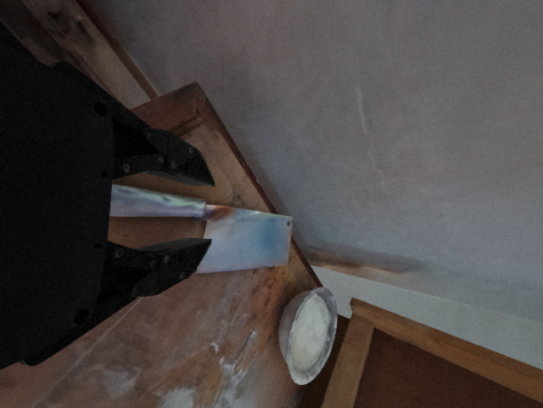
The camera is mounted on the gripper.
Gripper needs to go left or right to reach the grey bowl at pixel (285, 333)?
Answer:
Hmm, right.
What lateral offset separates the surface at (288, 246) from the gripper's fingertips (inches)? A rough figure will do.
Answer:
My estimate is 3 in right.
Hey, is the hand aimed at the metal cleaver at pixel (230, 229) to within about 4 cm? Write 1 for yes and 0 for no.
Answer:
1
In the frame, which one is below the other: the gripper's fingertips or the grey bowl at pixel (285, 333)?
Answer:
The grey bowl at pixel (285, 333) appears below the gripper's fingertips in the frame.
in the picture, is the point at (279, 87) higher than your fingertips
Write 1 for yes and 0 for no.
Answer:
1.
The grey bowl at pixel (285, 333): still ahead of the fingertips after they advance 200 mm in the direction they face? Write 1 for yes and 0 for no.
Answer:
0
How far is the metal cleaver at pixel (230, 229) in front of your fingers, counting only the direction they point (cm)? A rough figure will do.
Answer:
That'd be 8 cm.
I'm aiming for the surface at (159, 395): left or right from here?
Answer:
The surface at (159, 395)? left.
